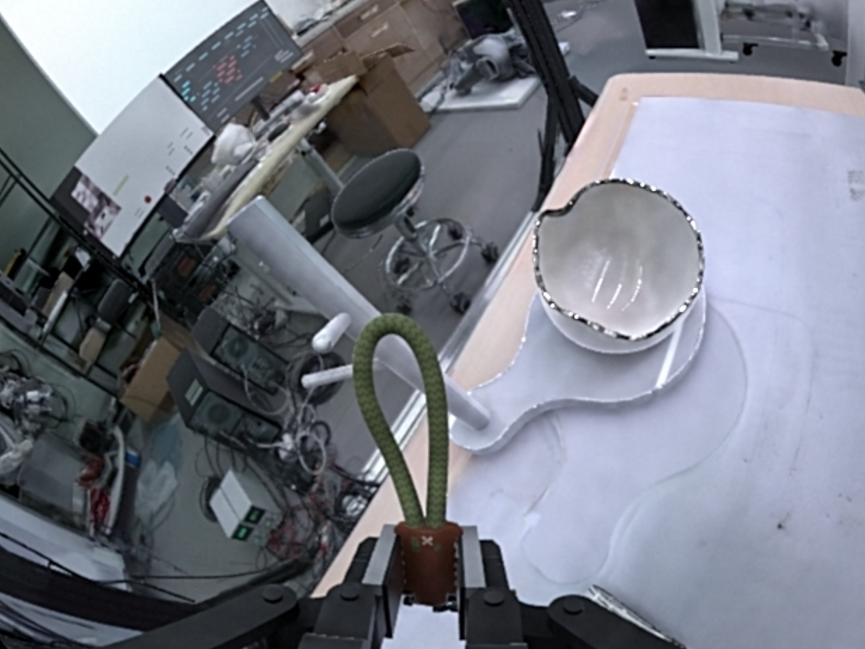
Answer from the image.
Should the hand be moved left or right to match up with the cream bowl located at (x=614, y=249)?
right
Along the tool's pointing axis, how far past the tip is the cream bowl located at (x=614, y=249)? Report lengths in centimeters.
21.1
